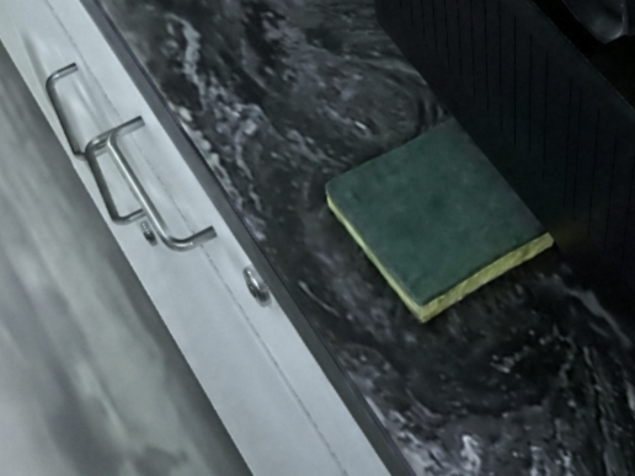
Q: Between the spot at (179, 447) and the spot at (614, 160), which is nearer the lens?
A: Should be the spot at (614, 160).
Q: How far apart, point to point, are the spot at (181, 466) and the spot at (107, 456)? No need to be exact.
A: Roughly 0.1 m.
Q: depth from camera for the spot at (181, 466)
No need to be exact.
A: Maybe 1.5 m.
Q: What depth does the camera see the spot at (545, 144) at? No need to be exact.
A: Roughly 0.5 m.
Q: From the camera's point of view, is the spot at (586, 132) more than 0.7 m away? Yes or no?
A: no
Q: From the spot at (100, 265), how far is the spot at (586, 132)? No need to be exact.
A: Estimated: 1.3 m.
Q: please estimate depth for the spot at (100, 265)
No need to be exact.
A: 1.7 m from the camera.
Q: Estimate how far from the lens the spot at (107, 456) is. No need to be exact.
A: Roughly 1.5 m from the viewpoint.
